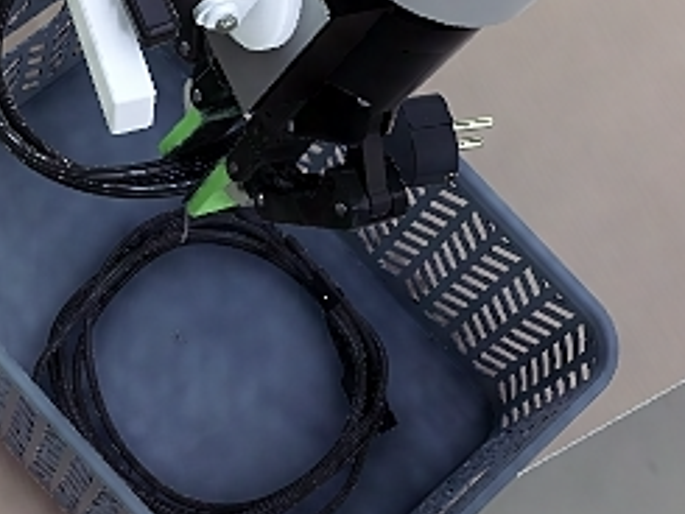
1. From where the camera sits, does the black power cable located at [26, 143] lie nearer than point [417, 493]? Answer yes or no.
Yes.
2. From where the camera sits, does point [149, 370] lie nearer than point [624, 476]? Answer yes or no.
Yes.
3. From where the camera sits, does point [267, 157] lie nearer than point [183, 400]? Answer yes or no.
Yes.
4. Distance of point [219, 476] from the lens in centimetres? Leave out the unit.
85.8
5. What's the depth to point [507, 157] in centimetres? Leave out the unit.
96.6
